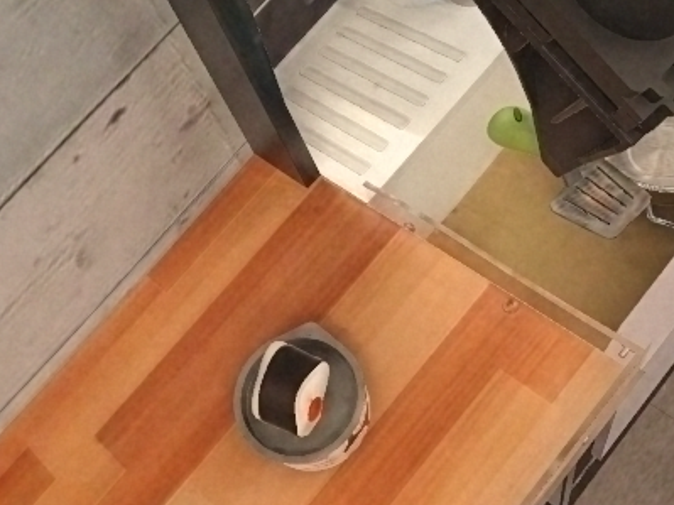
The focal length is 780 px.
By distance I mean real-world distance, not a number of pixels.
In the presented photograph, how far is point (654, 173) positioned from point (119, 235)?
347 mm

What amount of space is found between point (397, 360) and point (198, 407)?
110mm

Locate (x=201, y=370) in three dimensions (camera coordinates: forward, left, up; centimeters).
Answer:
(42.4, 7.5, -6.5)

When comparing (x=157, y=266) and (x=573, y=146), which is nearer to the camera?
(x=573, y=146)

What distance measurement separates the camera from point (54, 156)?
36.0 cm

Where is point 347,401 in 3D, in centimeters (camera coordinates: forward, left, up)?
(37.4, -0.5, -7.1)

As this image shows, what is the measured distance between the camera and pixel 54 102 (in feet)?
1.130

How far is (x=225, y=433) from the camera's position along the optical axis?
1.330ft

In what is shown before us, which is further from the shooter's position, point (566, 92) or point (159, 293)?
point (159, 293)

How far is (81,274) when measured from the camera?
1.366ft

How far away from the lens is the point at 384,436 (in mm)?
387

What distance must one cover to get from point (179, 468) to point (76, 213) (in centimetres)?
14.3

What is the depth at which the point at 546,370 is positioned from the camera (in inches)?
15.16

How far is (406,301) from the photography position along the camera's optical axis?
1.367 ft

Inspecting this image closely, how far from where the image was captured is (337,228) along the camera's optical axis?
446mm

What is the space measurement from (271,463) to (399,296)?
110mm

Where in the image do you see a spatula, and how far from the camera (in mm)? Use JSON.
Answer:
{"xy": [615, 225], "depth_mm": 381}

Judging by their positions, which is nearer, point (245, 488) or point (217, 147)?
point (245, 488)
